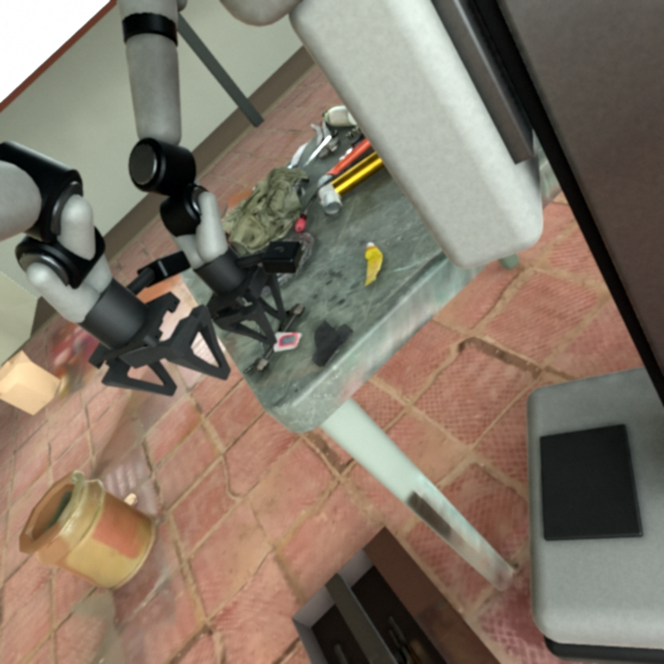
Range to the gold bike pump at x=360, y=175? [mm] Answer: 1022mm.
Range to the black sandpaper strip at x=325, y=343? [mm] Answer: 734mm.
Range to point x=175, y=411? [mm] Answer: 2383mm.
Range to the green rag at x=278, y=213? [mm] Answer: 1135mm.
